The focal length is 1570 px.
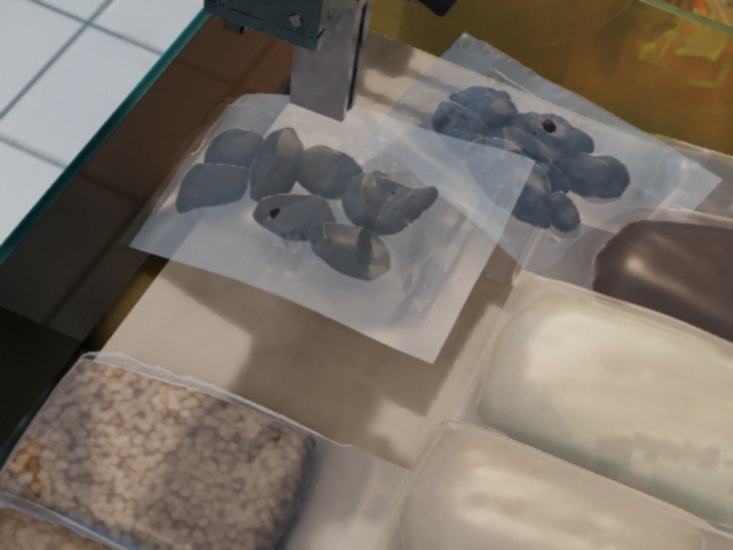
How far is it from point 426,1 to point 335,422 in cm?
18.3

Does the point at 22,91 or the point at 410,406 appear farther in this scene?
the point at 22,91

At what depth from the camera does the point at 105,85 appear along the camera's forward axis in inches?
72.73

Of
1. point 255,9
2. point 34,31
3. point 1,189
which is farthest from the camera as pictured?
point 34,31

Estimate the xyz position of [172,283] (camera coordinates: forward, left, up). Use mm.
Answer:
(696, 86, -4)

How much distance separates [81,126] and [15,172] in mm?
99

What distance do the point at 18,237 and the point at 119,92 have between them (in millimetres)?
1265

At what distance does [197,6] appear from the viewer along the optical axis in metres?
1.941

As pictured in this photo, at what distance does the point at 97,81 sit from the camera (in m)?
1.850

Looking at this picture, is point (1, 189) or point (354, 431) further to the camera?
point (1, 189)

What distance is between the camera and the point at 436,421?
66.2 centimetres

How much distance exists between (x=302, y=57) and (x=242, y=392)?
0.470 feet

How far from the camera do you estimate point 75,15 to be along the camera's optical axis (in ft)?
6.283

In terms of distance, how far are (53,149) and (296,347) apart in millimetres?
1160

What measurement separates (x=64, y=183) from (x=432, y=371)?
0.577 ft

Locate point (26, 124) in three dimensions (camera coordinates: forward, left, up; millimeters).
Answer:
(1800, 389, 172)

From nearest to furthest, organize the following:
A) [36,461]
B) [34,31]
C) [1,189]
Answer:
[36,461] → [1,189] → [34,31]

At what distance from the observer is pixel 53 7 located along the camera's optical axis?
1921 millimetres

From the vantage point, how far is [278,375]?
0.670 meters

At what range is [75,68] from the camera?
1.861 m

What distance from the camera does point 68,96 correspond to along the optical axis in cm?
183.2

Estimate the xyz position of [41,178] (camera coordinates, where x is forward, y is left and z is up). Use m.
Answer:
(1.753, 0.362, 0.108)

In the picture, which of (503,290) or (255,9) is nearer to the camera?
(255,9)
